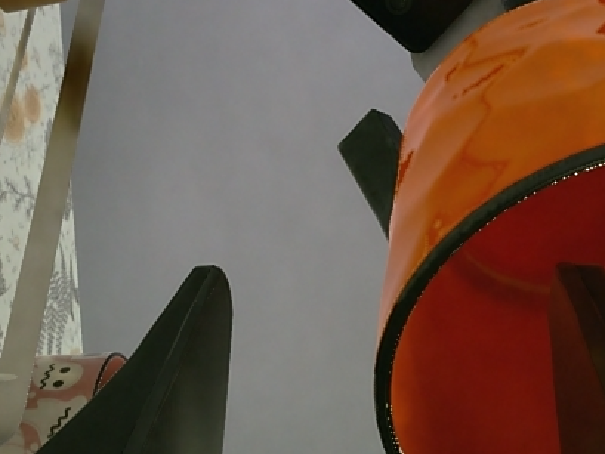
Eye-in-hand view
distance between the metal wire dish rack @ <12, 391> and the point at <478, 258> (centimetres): 22.0
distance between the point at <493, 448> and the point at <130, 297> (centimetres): 68.4
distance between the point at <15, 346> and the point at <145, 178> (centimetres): 46.0
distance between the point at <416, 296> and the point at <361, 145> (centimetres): 15.9
